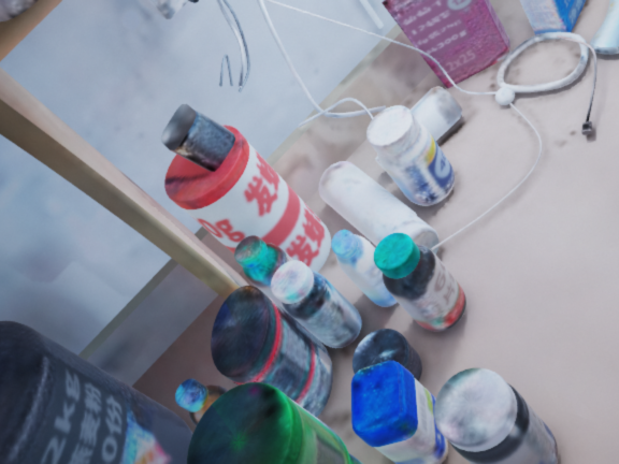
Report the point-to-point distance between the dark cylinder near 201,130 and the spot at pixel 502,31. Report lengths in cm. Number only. 37.9
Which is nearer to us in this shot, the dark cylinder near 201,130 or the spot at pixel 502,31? dark cylinder near 201,130
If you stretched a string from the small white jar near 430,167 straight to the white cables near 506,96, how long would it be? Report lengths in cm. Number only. 13.3
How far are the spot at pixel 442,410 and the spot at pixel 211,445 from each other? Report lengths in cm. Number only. 17.2
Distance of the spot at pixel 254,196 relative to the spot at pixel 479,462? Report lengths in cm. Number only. 34.8
